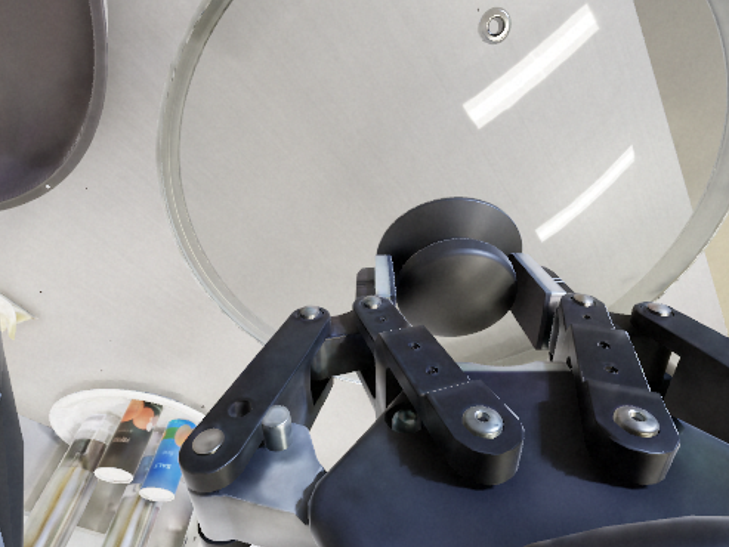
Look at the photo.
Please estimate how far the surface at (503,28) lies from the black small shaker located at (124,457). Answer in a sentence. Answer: Going straight from the surface at (503,28) to the black small shaker located at (124,457) covers 53.7 cm.
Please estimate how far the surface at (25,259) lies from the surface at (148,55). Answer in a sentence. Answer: Going straight from the surface at (25,259) to the surface at (148,55) covers 24.2 cm.
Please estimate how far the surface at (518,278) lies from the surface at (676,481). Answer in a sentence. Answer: Going straight from the surface at (518,278) to the surface at (676,481) covers 8.9 cm.
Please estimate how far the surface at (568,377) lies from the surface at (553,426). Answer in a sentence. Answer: Going straight from the surface at (568,377) to the surface at (553,426) covers 1.7 cm.
